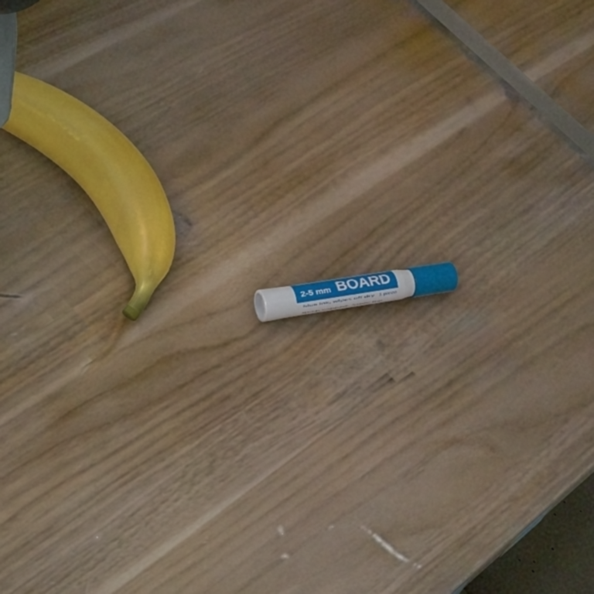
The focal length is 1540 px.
> Not the pixel distance, the real one: how far is the banana at (126, 203) from the marker at (305, 297)? [millimetres]
about 112 mm
> For this image, determine the depth of the marker at (305, 297). [millimetres]
about 859 mm
> does the banana at (126, 203) sit further than 1000 mm away from the lens
nope
> Estimate depth: point (79, 469). [millimetres]
about 785 mm
> checking depth order, point (72, 556) or point (20, 88) nearer the camera?
point (72, 556)
> Please report the distance between the lens and point (502, 215). [millimetres]
about 951 mm
